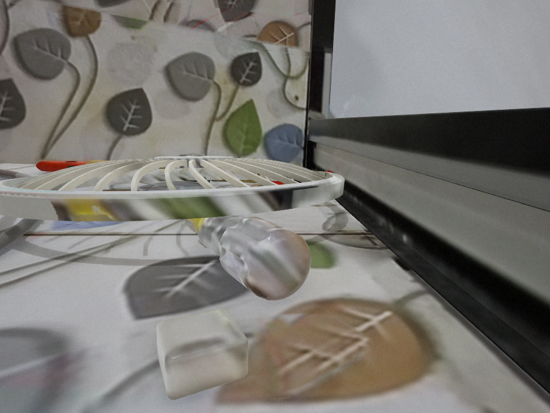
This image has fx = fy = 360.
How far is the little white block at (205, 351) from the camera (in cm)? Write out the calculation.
True size ≈ 1.9 cm
Edge pixels: (159, 362), (248, 341)
Size in pixels = √((248 − 159)² + (362 − 341)²) = 91 px
Distance = focal length × true size / size in pixels = 360 × 1.9 / 91 = 7.5 cm
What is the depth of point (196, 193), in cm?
14.0
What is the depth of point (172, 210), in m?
0.137
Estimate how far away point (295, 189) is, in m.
0.163
